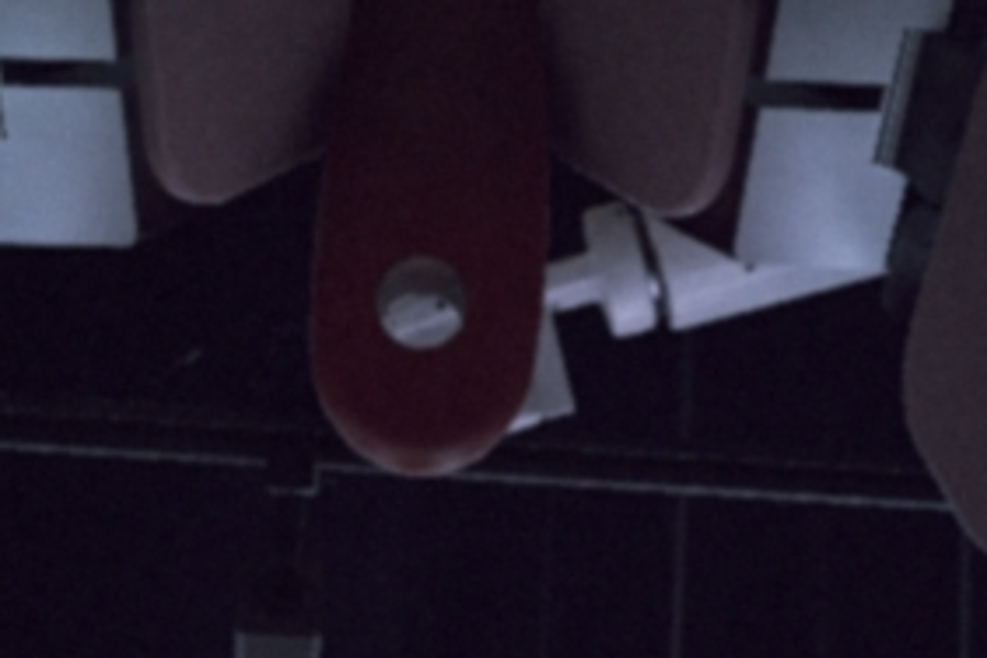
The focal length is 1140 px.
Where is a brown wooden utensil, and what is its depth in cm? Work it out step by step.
Location: (414, 33)
Opposite edges: (326, 172), (545, 181)
Size in the image = sqrt((545 - 326)^2 + (181 - 172)^2) = 219 px
Physical size: about 2.3 cm
Distance from the camera = focal length * physical size / size in the image = 1140 * 2.3 / 219 = 12.0 cm
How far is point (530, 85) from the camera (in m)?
0.120
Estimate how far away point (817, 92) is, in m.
0.105
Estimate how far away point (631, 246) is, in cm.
53.9
